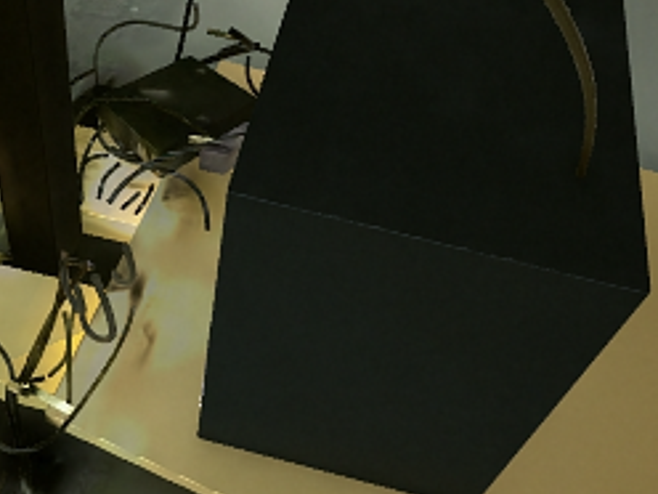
Input: Point (x=266, y=426) closer than point (x=86, y=120)? True or false?
Output: True.
Input: closer to camera: point (x=343, y=75) or point (x=165, y=131)?
Output: Point (x=343, y=75).
Input: Is point (x=423, y=412) less than 30 centimeters from the camera? True or false?
Output: False.
Input: So how far is point (x=266, y=426) from point (x=86, y=120)?
Output: 56.0 centimeters.
Input: Depth comparison between point (x=322, y=99) and point (x=104, y=73): which is farther?
Output: Point (x=104, y=73).
